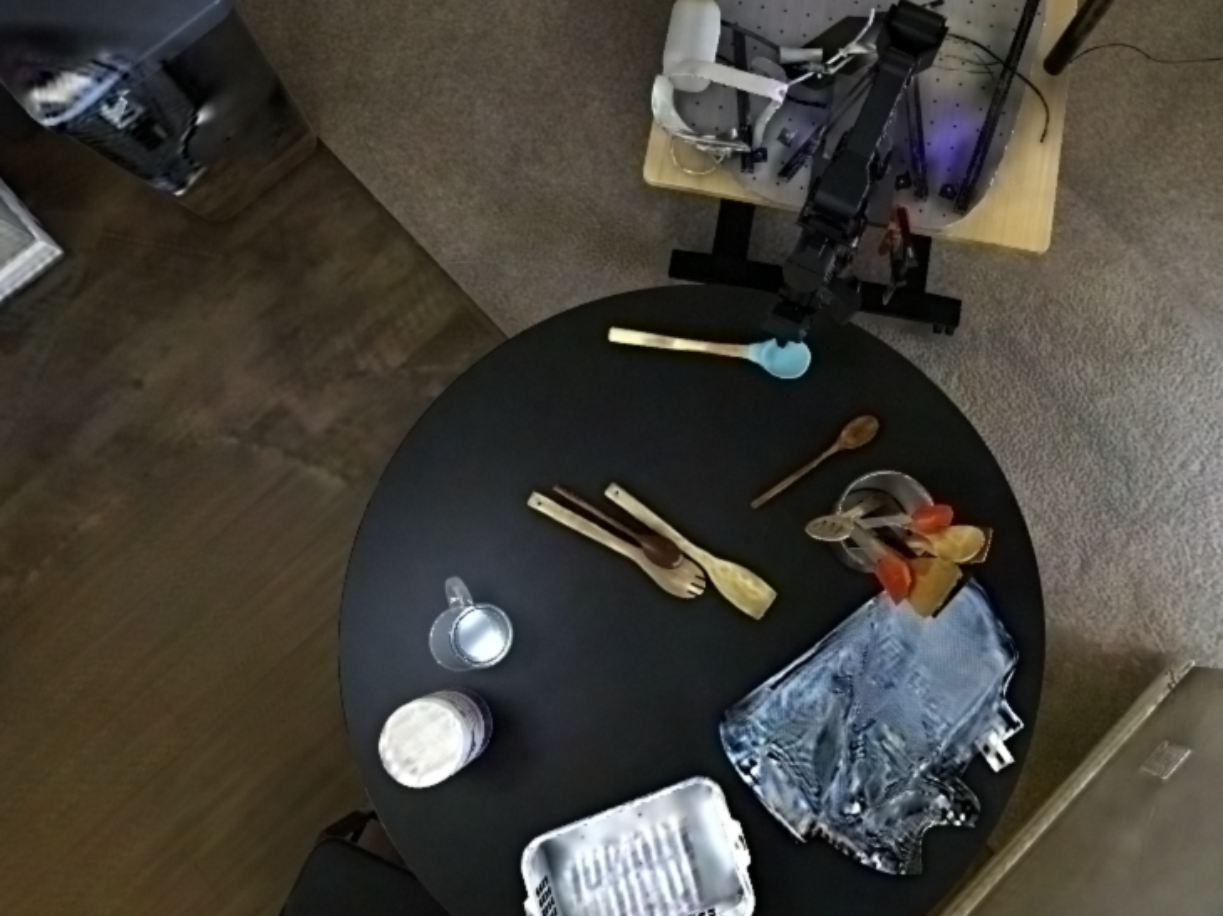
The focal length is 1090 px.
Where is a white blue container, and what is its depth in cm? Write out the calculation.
Location: (428, 754)
Endpoints: (416, 698), (454, 773)
Span in the image = √((454 - 416)² + (773 - 698)²) = 84 px
Physical span ≈ 10.7 cm
Depth = focal length · physical span / span in the image = 1090 · 10.7 / 84 = 138.8 cm
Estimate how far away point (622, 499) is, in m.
1.668
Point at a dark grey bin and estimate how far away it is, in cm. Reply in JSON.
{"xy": [99, 36], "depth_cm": 187.1}
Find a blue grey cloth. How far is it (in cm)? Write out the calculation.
Location: (866, 767)
Endpoints: (780, 824), (1015, 644)
Span in the image = √((1015 - 780)² + (824 - 644)²) = 296 px
Physical span ≈ 43.4 cm
Depth = focal length · physical span / span in the image = 1090 · 43.4 / 296 = 159.8 cm
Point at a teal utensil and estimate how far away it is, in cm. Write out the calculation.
Location: (769, 355)
Endpoints: (608, 337), (808, 362)
Span in the image = √((808 - 608)² + (362 - 337)²) = 202 px
Physical span ≈ 29.9 cm
Depth = focal length · physical span / span in the image = 1090 · 29.9 / 202 = 161.3 cm
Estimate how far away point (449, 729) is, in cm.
139.8
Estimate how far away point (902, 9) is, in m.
1.436
